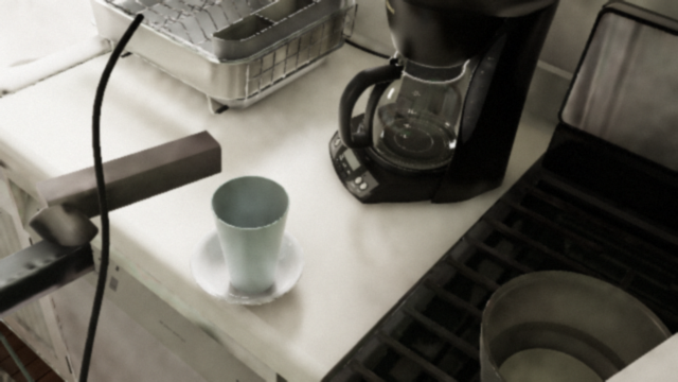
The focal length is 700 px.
> Give me the longest visible dimension of the grey-green cup located at column 257, row 245. Measure in meters.
0.138 m
> Identify the one closer to the camera: the dish rack located at column 269, row 64 or the grey-green cup located at column 257, row 245.
The grey-green cup
> gripper aperture needed for the grey-green cup located at column 257, row 245 (meters)?
0.078 m
> Guess how far the stove grate is from the lens. Measure in meters.
0.760 m
